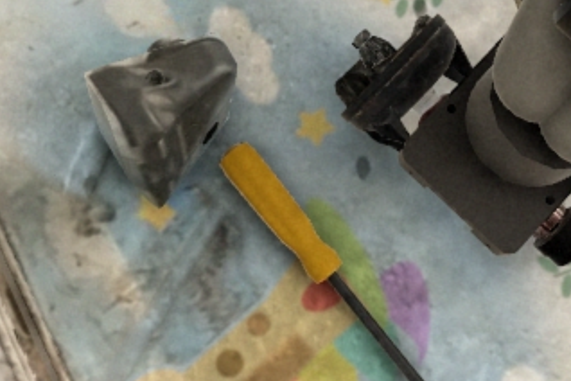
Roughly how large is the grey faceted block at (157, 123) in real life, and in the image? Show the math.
Real size ~ 7.2 cm
Edge pixels: (109, 145), (233, 90)
Size in the image = sqrt((233 - 109)**2 + (145 - 90)**2) = 136 px
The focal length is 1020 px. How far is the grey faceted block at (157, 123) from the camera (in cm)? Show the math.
Distance from the camera = focal length * real size / size in the image = 1020 * 7.2 / 136 = 54.0 cm
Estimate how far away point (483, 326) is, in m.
0.540
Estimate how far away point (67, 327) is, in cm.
53.0
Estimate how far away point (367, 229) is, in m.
0.553
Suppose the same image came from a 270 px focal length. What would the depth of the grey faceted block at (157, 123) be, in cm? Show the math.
Distance from the camera = focal length * real size / size in the image = 270 * 7.2 / 136 = 14.3 cm
